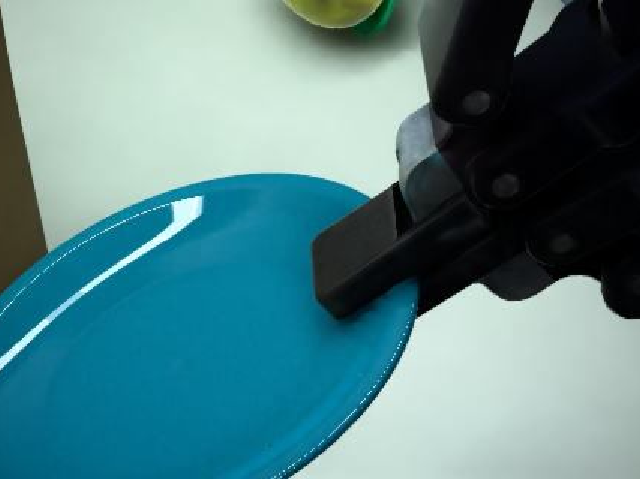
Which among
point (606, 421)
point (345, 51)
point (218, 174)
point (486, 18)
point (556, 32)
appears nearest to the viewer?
point (486, 18)

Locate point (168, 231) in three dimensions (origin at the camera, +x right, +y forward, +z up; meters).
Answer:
(-0.031, 0.499, 0.002)

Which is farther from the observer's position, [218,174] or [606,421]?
[218,174]

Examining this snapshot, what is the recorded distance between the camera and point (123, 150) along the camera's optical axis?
0.673 metres

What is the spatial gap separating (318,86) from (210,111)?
1.28 inches

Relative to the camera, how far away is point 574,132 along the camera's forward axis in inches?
17.09

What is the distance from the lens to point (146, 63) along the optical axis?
0.706 meters

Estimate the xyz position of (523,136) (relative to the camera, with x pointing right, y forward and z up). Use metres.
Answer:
(0.036, 0.435, 0.018)

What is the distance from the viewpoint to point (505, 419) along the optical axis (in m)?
0.583

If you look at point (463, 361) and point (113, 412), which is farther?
point (463, 361)

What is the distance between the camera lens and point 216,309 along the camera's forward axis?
480mm

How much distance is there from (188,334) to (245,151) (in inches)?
7.80

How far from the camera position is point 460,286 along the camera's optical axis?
45.7 cm

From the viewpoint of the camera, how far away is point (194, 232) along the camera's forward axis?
1.632 feet

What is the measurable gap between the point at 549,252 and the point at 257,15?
0.291 meters

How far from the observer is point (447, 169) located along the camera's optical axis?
0.445 meters

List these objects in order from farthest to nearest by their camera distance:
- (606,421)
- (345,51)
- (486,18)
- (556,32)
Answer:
(345,51), (606,421), (556,32), (486,18)

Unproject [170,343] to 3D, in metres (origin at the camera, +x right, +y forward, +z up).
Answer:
(-0.029, 0.477, -0.020)

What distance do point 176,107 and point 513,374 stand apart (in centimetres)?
14.6

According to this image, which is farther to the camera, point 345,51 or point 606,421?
point 345,51

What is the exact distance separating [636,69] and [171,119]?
0.278 meters

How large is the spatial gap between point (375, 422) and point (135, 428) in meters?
0.131

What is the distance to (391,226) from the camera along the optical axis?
18.00 inches
